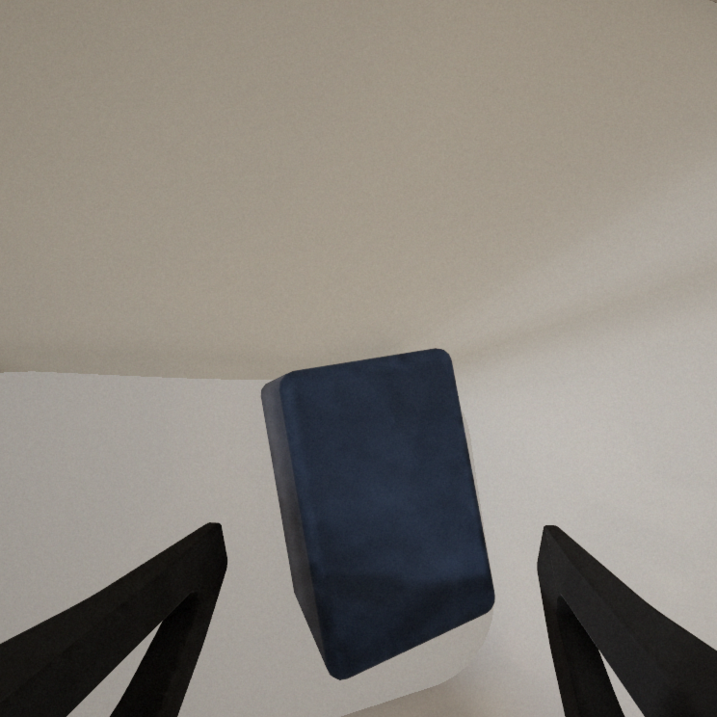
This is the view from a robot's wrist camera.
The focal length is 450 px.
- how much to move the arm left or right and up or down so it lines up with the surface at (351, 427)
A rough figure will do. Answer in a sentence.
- Move 0in left and 1in up to align with the surface at (351, 427).
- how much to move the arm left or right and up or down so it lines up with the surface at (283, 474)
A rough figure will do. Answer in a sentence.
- Move 1in left and 0in up to align with the surface at (283, 474).
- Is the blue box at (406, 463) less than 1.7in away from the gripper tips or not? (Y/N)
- Y
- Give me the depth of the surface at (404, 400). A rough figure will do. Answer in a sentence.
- It's roughly 4in from the lens.
